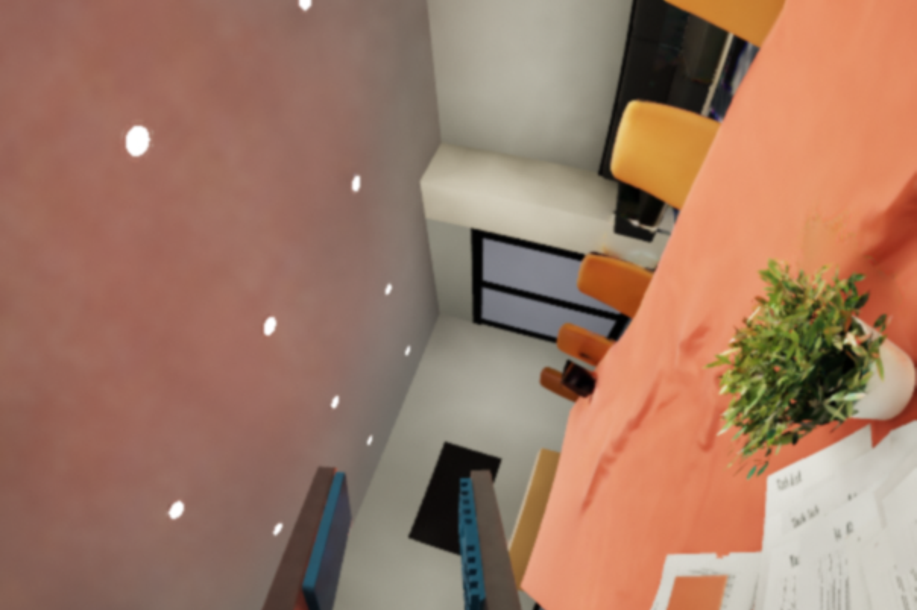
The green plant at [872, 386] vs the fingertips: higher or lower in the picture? Higher
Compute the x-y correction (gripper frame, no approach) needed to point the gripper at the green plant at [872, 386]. Right: 16.5in, down: 2.3in
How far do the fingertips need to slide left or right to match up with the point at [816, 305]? Right: 14.1in
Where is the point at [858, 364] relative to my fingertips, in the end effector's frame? Right: 14.5in, down: 1.1in, forward: 4.2in
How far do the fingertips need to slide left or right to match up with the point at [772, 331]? Right: 12.4in
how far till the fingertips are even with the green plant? 4.4in
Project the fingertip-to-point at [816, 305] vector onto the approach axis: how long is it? 6.6in
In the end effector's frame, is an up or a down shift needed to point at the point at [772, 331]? Down
